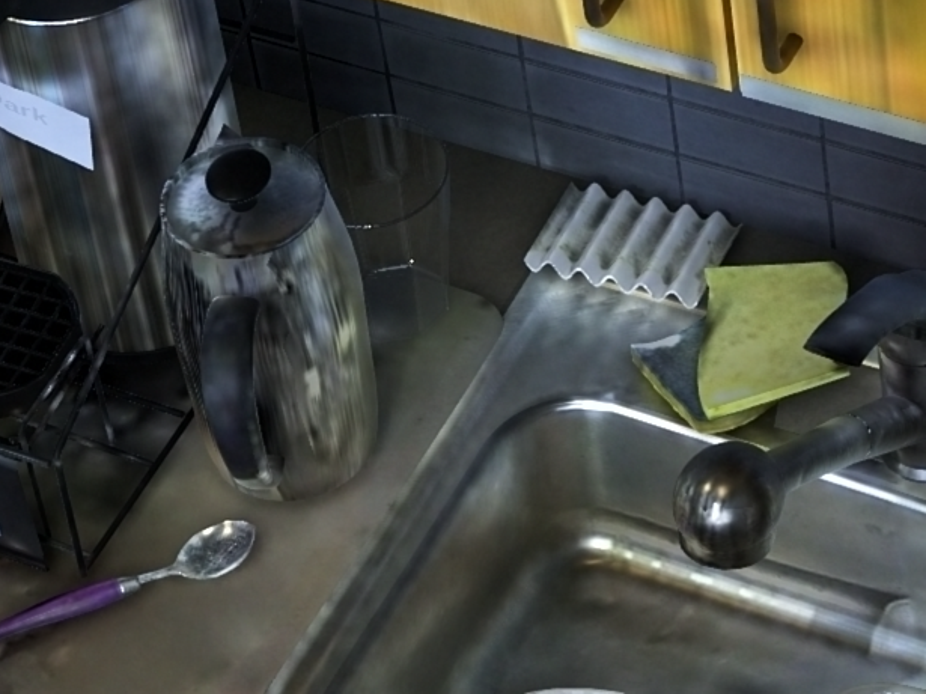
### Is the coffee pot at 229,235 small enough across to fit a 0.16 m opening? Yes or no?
yes

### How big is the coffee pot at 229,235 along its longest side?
around 0.23 m

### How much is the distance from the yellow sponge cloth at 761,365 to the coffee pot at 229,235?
around 0.34 m

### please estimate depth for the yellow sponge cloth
around 2.96 m

